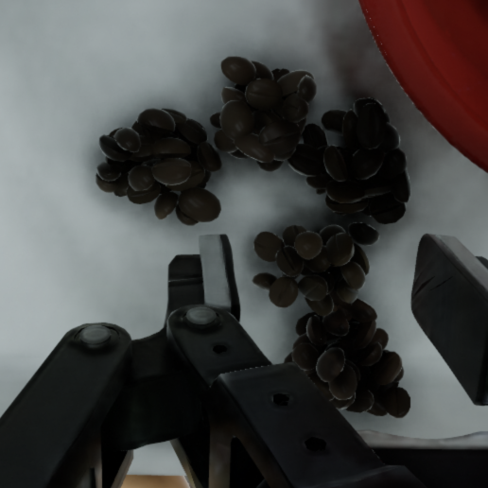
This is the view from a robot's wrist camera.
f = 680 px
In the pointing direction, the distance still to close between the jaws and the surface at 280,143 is 14 mm.
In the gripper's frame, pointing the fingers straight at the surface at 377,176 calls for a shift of 19 mm right and 16 mm up.
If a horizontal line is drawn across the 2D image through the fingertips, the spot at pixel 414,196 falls above it.
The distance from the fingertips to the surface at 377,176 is 33 mm.
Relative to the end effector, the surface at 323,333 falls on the right.
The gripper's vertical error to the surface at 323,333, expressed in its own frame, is 37 mm down.
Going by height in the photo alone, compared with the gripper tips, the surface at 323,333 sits lower.
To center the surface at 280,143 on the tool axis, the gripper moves 8 mm left and 27 mm up.
